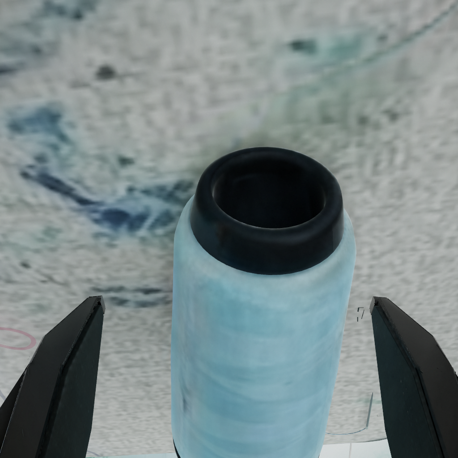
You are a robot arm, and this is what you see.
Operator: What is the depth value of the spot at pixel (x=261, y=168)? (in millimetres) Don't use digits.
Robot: One hundred eleven millimetres
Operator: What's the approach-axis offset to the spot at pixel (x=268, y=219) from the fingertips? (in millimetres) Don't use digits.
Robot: Six millimetres
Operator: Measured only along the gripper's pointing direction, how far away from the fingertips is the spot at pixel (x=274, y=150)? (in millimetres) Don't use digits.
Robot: Six millimetres
